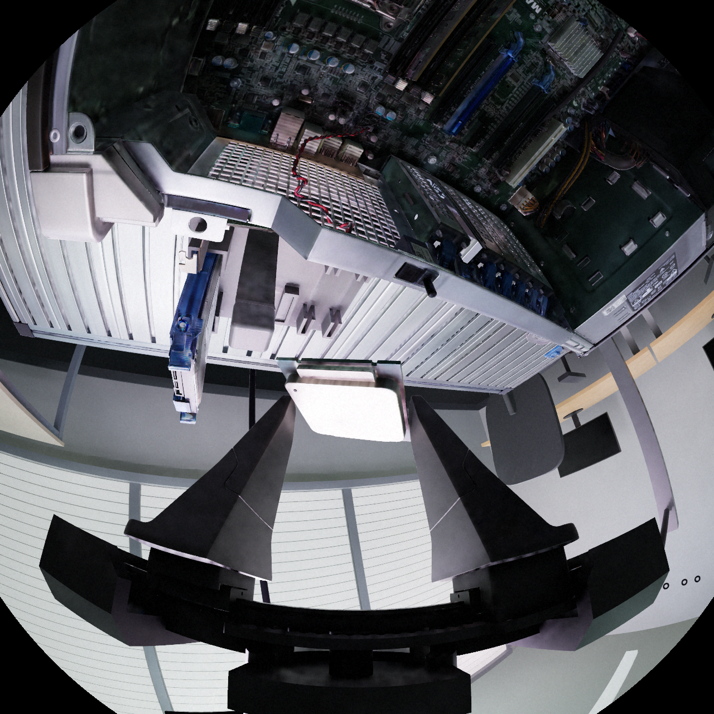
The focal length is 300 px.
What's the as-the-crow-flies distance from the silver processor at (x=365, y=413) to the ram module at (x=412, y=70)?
about 21.5 centimetres

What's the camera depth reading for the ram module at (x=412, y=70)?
about 12.8 centimetres

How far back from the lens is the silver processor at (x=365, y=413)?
about 10.8 centimetres

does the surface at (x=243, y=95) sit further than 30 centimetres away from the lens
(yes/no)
no

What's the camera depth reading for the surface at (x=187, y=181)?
about 8.5 centimetres

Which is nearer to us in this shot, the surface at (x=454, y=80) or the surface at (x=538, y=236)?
the surface at (x=454, y=80)

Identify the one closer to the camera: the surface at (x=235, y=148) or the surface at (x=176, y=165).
the surface at (x=176, y=165)

